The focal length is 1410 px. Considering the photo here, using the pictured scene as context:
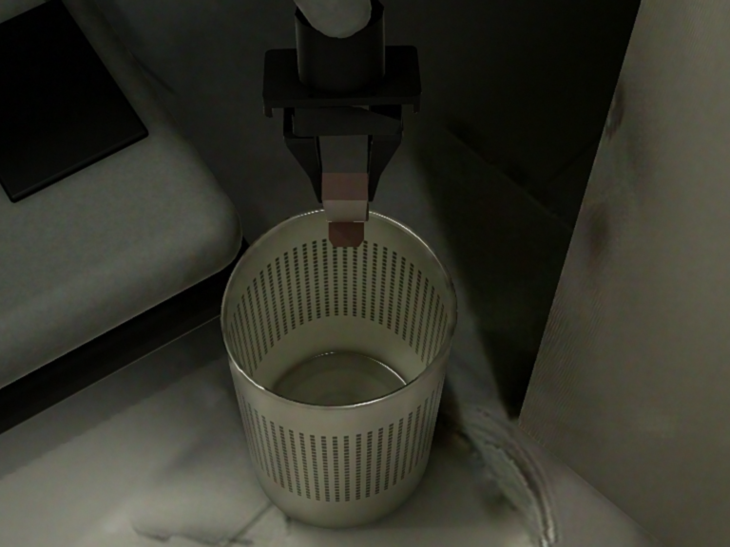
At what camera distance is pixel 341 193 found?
930 millimetres

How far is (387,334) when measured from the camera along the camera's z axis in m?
1.443

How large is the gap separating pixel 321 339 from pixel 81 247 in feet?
0.930

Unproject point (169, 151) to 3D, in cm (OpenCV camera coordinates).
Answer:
(-19.1, -12.0, 138.3)

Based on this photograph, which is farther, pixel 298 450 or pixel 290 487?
pixel 290 487

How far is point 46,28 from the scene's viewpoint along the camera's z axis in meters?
1.439

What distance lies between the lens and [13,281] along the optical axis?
1.312 m

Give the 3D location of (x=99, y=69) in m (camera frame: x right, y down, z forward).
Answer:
(-0.267, -0.205, 1.416)

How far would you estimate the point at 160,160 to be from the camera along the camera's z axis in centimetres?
137.6

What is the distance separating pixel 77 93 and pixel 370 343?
393 millimetres

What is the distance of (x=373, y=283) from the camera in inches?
53.67

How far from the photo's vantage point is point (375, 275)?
1.347 meters

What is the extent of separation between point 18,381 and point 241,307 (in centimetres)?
24.7

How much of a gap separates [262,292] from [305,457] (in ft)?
0.533

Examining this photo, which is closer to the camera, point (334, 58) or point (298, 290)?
point (334, 58)

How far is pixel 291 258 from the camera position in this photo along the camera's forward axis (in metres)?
1.304

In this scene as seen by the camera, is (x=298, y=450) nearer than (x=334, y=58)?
No
